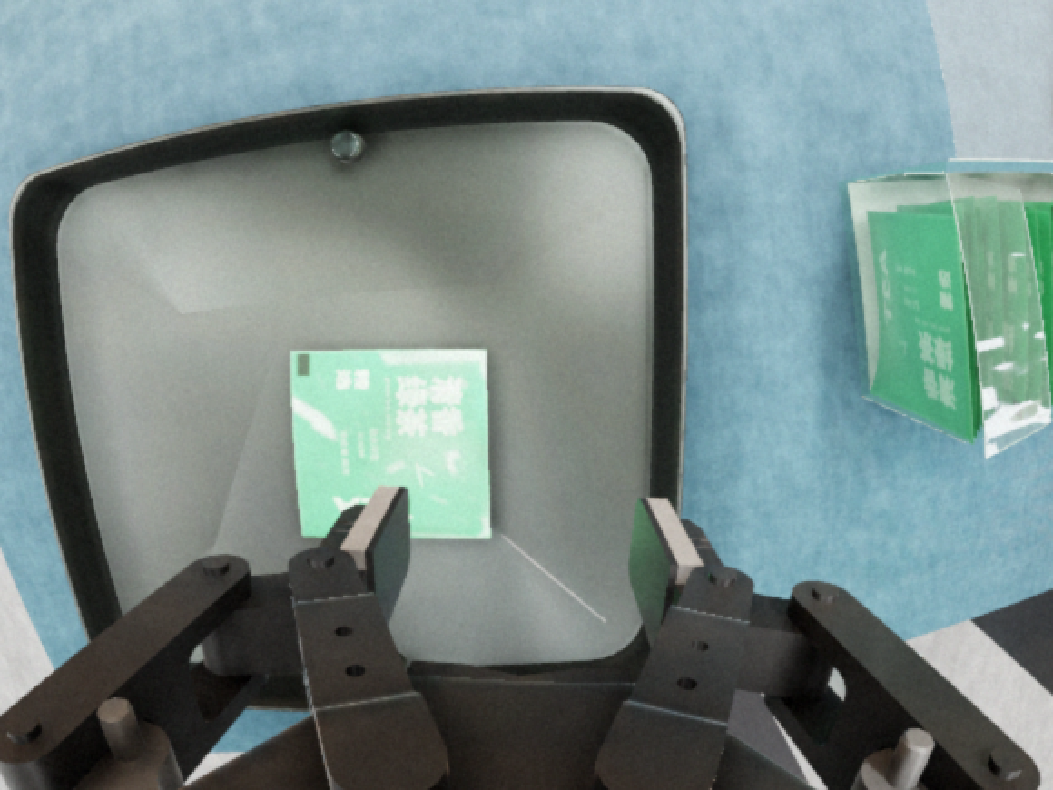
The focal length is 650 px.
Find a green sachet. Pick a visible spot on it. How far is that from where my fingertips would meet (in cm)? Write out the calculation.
Where the fingertips would meet: pixel (521, 534), depth ~ 15.4 cm
Green sachet: pixel (356, 414), depth ~ 27.9 cm
Forward = object depth - fingertip depth = 27.9 - 15.4 = 12.5 cm
Right of the fingertips ~ -7.6 cm
Down from the fingertips ~ -3.7 cm
Distance = sqrt(forward**2 + right**2 + down**2) = sqrt(12.5**2 + (-7.6)**2 + (-3.7)**2) = 15.1 cm
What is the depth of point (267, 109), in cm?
24.5
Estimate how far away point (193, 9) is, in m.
0.226
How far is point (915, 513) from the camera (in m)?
0.315
